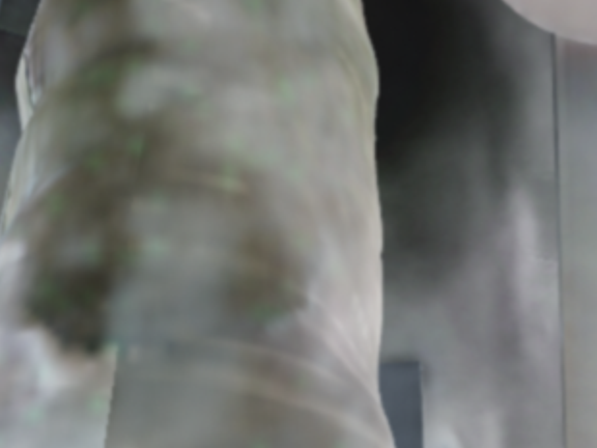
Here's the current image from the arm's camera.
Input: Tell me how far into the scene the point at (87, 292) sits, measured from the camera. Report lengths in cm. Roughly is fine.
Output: Maybe 19 cm.
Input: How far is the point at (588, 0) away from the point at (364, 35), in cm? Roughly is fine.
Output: That's roughly 63 cm.
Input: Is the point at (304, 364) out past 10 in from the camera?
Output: No
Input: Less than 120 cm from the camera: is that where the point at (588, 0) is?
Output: Yes
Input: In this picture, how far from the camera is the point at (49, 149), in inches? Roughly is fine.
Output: 8 in, roughly.
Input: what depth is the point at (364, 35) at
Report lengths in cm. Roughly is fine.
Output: About 26 cm from the camera.
